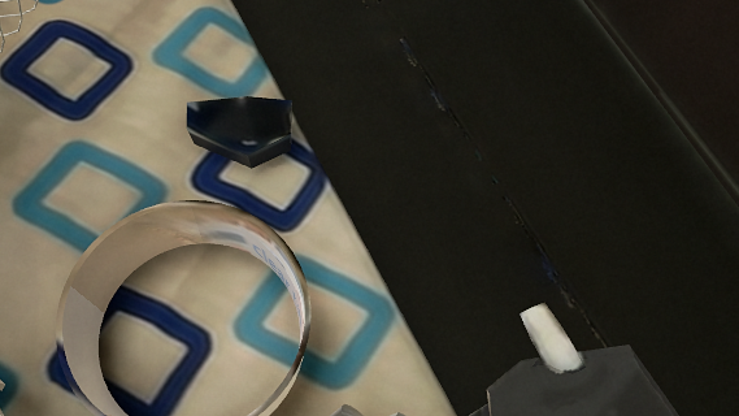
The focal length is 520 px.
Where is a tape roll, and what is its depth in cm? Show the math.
Position in the image: (74, 330)
Endpoints: (55, 323), (310, 323)
Size in the image = 310 - 55 = 255 px
Real size ~ 8.3 cm
Distance from the camera = focal length * real size / size in the image = 520 * 8.3 / 255 = 16.9 cm
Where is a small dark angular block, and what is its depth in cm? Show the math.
Position in the image: (240, 122)
Endpoints: (187, 129), (290, 134)
Size in the image = sqrt((290 - 187)**2 + (134 - 129)**2) = 103 px
Real size ~ 4.3 cm
Distance from the camera = focal length * real size / size in the image = 520 * 4.3 / 103 = 21.7 cm
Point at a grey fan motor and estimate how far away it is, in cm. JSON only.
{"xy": [592, 412], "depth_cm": 12.6}
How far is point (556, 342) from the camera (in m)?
0.135
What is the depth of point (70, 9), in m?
0.248
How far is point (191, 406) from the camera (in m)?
0.190
